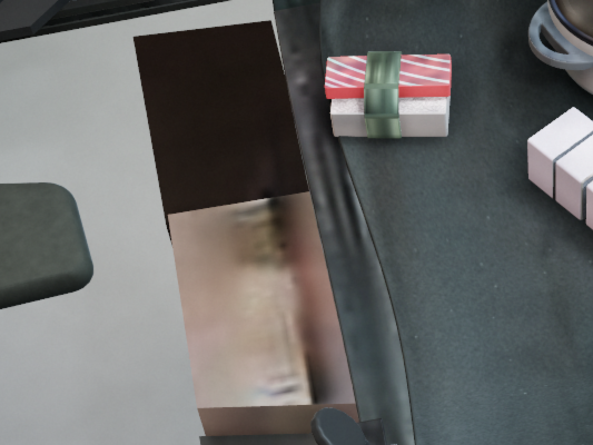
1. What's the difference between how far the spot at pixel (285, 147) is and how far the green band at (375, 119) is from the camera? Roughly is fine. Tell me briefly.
Approximately 45 centimetres.
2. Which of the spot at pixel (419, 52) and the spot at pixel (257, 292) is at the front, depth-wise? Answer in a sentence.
The spot at pixel (419, 52) is the nearer one.
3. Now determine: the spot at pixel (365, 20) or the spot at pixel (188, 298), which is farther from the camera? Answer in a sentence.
It would be the spot at pixel (188, 298).
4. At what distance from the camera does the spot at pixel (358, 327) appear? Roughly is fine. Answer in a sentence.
The spot at pixel (358, 327) sits about 97 centimetres away.
